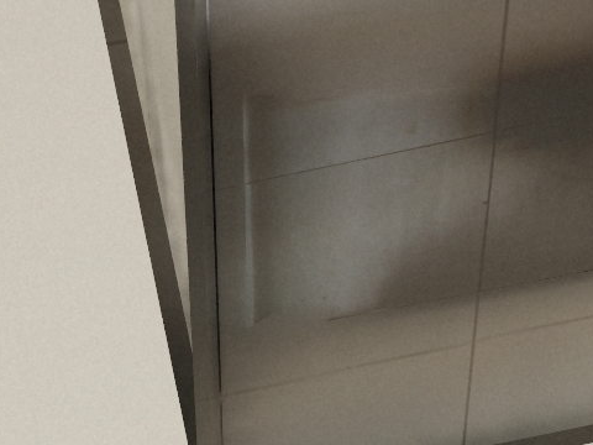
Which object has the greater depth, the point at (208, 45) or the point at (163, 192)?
the point at (163, 192)
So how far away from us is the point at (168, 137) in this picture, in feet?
7.7 ft
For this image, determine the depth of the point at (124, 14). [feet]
8.8 ft
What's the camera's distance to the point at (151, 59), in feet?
7.9 ft
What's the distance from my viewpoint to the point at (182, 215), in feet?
7.7 ft
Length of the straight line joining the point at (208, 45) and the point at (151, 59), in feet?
1.9 ft
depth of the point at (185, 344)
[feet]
8.3 ft
